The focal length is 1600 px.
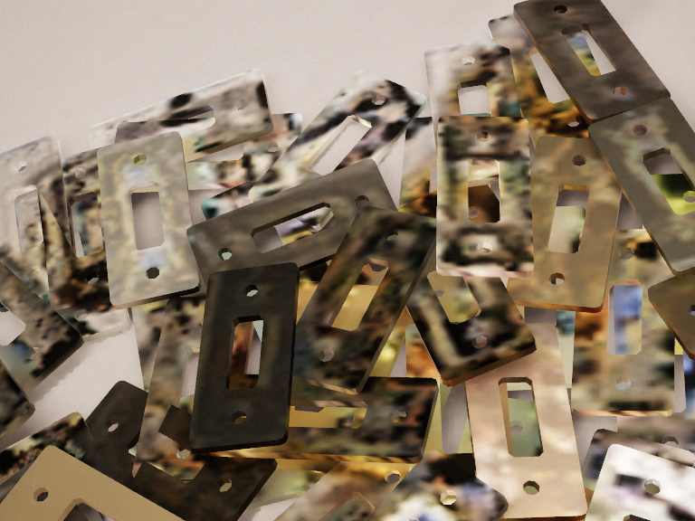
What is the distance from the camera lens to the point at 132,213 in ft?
1.229

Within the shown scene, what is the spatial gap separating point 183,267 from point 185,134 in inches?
1.63

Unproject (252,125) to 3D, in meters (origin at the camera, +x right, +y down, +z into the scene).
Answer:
(-0.023, -0.032, 0.383)

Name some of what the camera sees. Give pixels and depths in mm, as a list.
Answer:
- slotted metal plate (360,240): 352 mm

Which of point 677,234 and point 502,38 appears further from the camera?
point 502,38

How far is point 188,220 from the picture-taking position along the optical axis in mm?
369

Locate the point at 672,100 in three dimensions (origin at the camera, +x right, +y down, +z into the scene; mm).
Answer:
(73, -36, 361)

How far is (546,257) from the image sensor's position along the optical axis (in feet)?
1.125

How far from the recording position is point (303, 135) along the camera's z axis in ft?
1.250

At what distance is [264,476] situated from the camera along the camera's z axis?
32.5cm

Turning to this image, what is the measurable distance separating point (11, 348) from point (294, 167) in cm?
7.7

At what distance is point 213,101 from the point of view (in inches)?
15.40

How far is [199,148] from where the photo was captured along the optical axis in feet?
1.259

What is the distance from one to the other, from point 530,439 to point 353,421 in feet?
0.122

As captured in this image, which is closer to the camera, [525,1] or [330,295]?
[330,295]

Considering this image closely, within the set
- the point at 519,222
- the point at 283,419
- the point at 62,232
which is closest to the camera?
the point at 283,419

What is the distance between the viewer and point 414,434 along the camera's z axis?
0.318 metres

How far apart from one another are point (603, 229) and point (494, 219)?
0.082 ft
